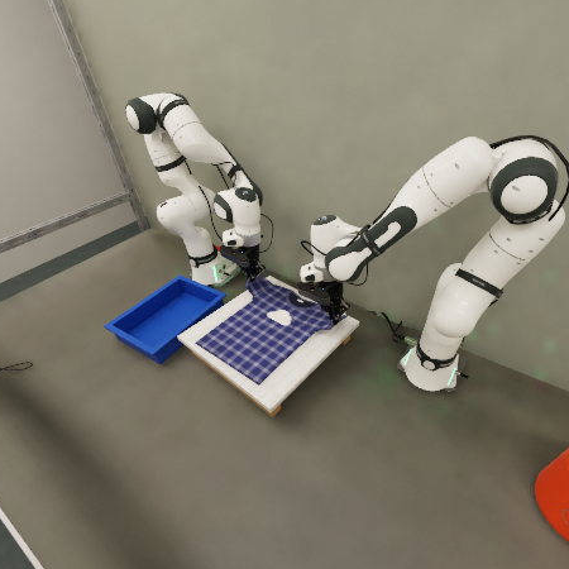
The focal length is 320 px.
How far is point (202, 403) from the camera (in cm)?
105.4
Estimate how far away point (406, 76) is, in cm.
81.3
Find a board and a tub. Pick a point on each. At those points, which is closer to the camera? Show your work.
Board: at (269, 393), depth ≈ 96.6 cm
Tub: at (142, 329), depth ≈ 130.6 cm
Depths: 96.6 < 130.6
Closer to the camera: board
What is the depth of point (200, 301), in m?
1.425
